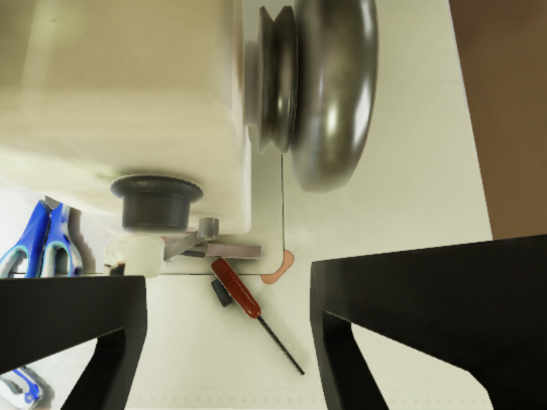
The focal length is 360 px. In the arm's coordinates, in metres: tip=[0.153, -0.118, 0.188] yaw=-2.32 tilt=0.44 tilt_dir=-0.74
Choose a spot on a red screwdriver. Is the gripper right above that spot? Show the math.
Red screwdriver: pixel (223, 273)
Going straight down, the gripper lands at: (244, 295)
Error right in the image ≈ -0.018 m
Error up in the image ≈ 0.020 m
Image right, in the arm's axes = (cos(yaw), sin(yaw)) = (cos(-2.32), sin(-2.32)) = (-0.681, -0.732)
Image up, in the arm's axes = (-sin(yaw), cos(yaw)) = (0.732, -0.681)
Move = error right · image right + error up · image up = -0.018 · (-0.681, -0.732) + 0.020 · (0.732, -0.681) = (0.027, 0.000) m
Goal = tip + move = (0.153, -0.118) + (0.027, 0.000) = (0.180, -0.118) m
Distance to move = √(0.027² + 0.000²) = 0.027 m
Lined up (within 0.02 m)? 0.027 ≥ 0.02, so no
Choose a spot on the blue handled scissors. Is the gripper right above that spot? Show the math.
Blue handled scissors: pixel (34, 249)
Going straight down, the gripper lands at: (244, 295)
Error right in the image ≈ -0.194 m
Error up in the image ≈ 0.042 m
Image right, in the arm's axes = (cos(yaw), sin(yaw)) = (cos(-2.32), sin(-2.32)) = (-0.681, -0.732)
Image up, in the arm's axes = (-sin(yaw), cos(yaw)) = (0.732, -0.681)
Move = error right · image right + error up · image up = -0.194 · (-0.681, -0.732) + 0.042 · (0.732, -0.681) = (0.163, 0.113) m
Goal = tip + move = (0.153, -0.118) + (0.163, 0.113) = (0.316, -0.005) m
Distance to move = √(0.163² + 0.113²) = 0.198 m
Lined up (within 0.02 m)? 0.198 ≥ 0.02, so no
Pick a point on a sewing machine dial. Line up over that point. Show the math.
Sewing machine dial: pixel (151, 205)
Going straight down, the gripper lands at: (244, 295)
Error right in the image ≈ -0.047 m
Error up in the image ≈ 0.048 m
Image right, in the arm's axes = (cos(yaw), sin(yaw)) = (cos(-2.32), sin(-2.32)) = (-0.681, -0.732)
Image up, in the arm's axes = (-sin(yaw), cos(yaw)) = (0.732, -0.681)
Move = error right · image right + error up · image up = -0.047 · (-0.681, -0.732) + 0.048 · (0.732, -0.681) = (0.067, 0.002) m
Goal = tip + move = (0.153, -0.118) + (0.067, 0.002) = (0.220, -0.116) m
Distance to move = √(0.067² + 0.002²) = 0.067 m
Lined up before the move (within 0.02 m)? 0.067 ≥ 0.02, so no
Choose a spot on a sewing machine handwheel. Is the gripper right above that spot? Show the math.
Sewing machine handwheel: pixel (317, 113)
Going straight down, the gripper lands at: (244, 295)
Error right in the image ≈ 0.032 m
Error up in the image ≈ 0.070 m
Image right, in the arm's axes = (cos(yaw), sin(yaw)) = (cos(-2.32), sin(-2.32)) = (-0.681, -0.732)
Image up, in the arm's axes = (-sin(yaw), cos(yaw)) = (0.732, -0.681)
Move = error right · image right + error up · image up = 0.032 · (-0.681, -0.732) + 0.070 · (0.732, -0.681) = (0.029, -0.071) m
Goal = tip + move = (0.153, -0.118) + (0.029, -0.071) = (0.182, -0.189) m
Distance to move = √(0.029² + (-0.071)²) = 0.077 m
Lined up (within 0.02 m)? 0.077 ≥ 0.02, so no
